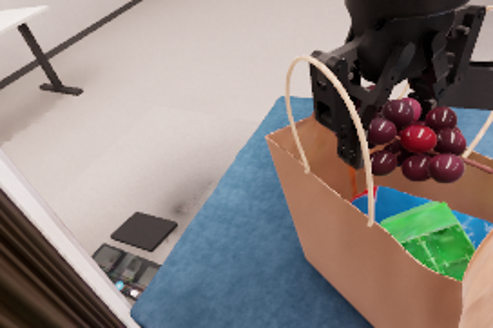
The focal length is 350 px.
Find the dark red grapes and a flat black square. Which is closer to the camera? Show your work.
Dark red grapes: pixel (388, 124), depth ~ 26.1 cm
Flat black square: pixel (138, 229), depth ~ 161.5 cm
Depths: 26.1 < 161.5
Answer: dark red grapes
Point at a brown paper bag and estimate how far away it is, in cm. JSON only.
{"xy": [492, 303], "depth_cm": 27.5}
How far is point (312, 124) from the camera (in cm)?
38.5
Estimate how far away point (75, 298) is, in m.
0.697
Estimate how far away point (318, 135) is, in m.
0.402
